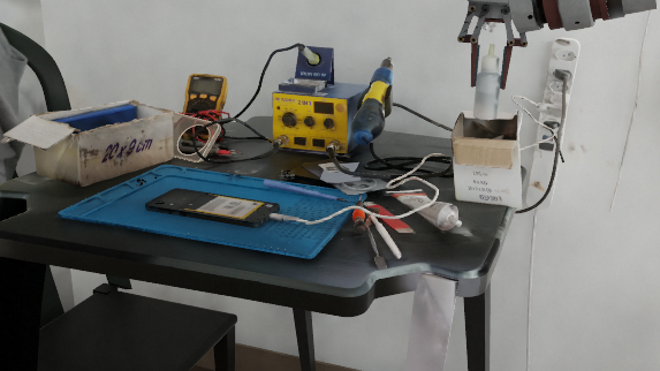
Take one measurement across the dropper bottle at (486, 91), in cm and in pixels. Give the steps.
Actual size ≈ 6.9 cm
Edges: (484, 119), (489, 72)
Apparent size = √((489 - 484)² + (119 - 72)²) = 47 px
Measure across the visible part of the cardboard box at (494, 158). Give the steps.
Actual size ≈ 10.4 cm
Edges: (452, 158), (520, 159)
Apparent size = √((520 - 452)² + (159 - 158)²) = 68 px
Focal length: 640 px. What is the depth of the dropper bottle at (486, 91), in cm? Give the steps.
Depth = focal length · actual size / apparent size = 640 · 6.9 / 47 = 94.0 cm
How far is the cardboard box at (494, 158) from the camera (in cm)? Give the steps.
Depth = focal length · actual size / apparent size = 640 · 10.4 / 68 = 97.9 cm
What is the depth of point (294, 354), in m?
1.672
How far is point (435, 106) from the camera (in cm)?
136.7
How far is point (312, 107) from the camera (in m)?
1.153
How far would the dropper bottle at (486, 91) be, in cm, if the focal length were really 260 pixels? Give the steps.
Depth = focal length · actual size / apparent size = 260 · 6.9 / 47 = 38.2 cm
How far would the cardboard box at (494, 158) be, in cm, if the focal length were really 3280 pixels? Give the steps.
Depth = focal length · actual size / apparent size = 3280 · 10.4 / 68 = 501.6 cm
